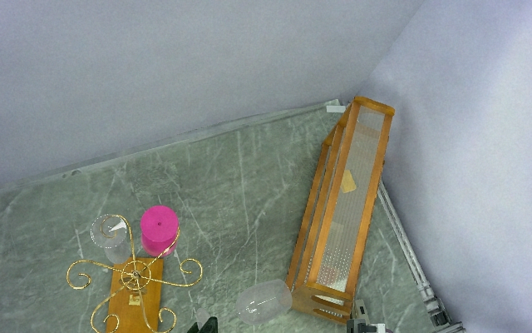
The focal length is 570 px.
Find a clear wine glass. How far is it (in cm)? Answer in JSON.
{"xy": [271, 293], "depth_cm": 106.5}
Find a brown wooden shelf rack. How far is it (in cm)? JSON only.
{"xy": [364, 136], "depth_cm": 137.9}
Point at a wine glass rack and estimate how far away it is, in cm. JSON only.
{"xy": [143, 280], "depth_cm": 142.5}
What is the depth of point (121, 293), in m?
1.41
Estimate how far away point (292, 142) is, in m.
1.66
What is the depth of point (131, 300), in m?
1.40
